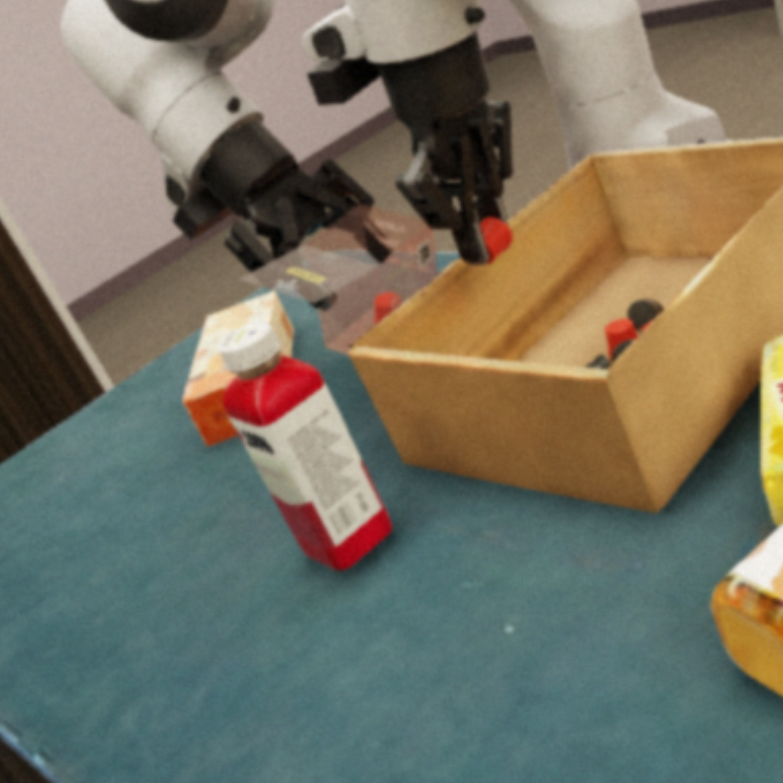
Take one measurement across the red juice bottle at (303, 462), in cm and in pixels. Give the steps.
Actual span ≈ 7.3 cm
Endpoints: (264, 482), (352, 438)
Span in the image = sqrt((352 - 264)^2 + (482 - 438)^2) = 98 px
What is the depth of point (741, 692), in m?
0.534
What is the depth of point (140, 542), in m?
0.889
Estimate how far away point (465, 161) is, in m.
0.751
